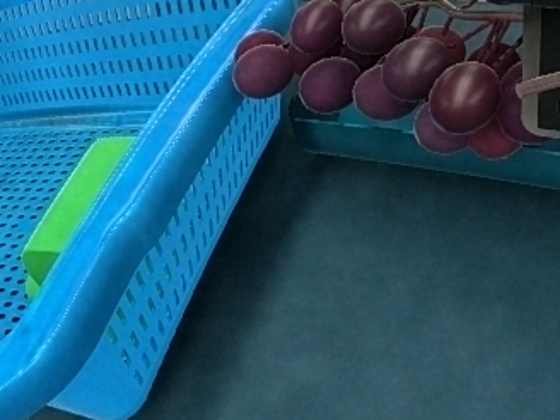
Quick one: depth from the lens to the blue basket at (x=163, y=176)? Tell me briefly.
I'd say 17.1 centimeters.
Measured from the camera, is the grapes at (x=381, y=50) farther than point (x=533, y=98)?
yes
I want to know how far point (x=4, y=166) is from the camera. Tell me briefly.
39.8 centimeters from the camera.
